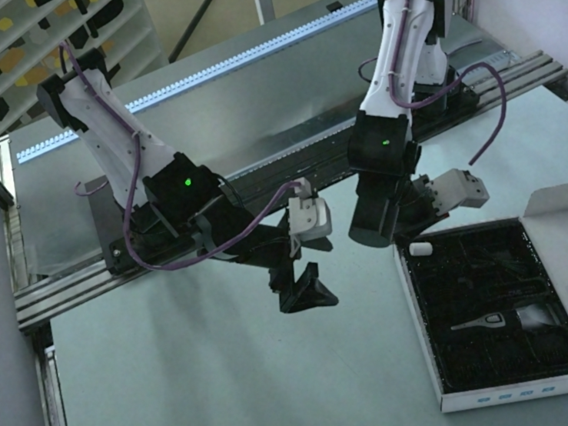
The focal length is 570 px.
The distance from the camera to the spot at (297, 18) exceeds that to the spot at (556, 160) by 412 millimeters.
In the real scene, the comb attachment at pixel (504, 351) and the spot at (379, 162) are separated by 356 millimeters, point to point.
The 3D distance between the spot at (28, 257) and the spot at (323, 9) comes to 969 millimeters.
Depth-wise, of the comb attachment at pixel (504, 351) and the spot at (28, 257), the nearer is the comb attachment at pixel (504, 351).
The estimated distance from the spot at (265, 294) to the spot at (35, 251) is 505 millimeters.
The spot at (379, 162) lies at roughly 715 millimeters from the camera.
